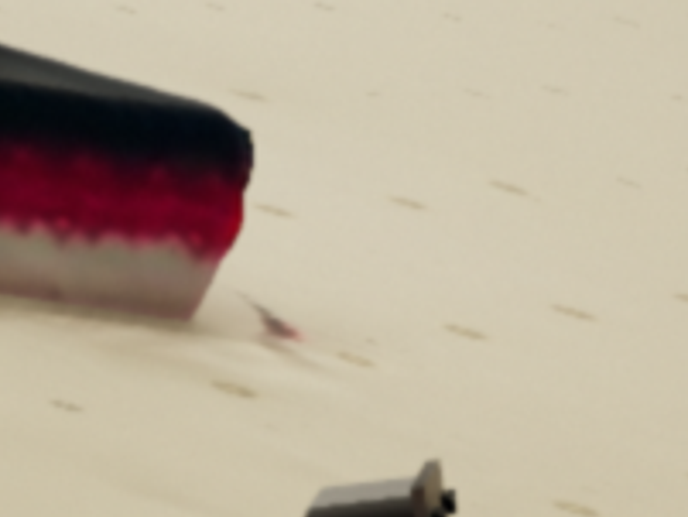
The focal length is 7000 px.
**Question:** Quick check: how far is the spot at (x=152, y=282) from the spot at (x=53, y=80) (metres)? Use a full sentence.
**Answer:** As the crow flies, the spot at (x=152, y=282) to the spot at (x=53, y=80) is 0.06 m.

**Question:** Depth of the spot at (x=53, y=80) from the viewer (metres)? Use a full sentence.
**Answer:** Seen from the camera, the spot at (x=53, y=80) lies at a depth of 1.90 m.

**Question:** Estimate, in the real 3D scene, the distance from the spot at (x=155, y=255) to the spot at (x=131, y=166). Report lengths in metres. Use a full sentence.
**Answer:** In the real scene, the spot at (x=155, y=255) and the spot at (x=131, y=166) are separated by 0.03 m, point to point.

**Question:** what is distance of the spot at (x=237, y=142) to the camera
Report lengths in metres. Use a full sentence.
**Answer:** As far as I can tell, the spot at (x=237, y=142) is 1.92 m from the camera.

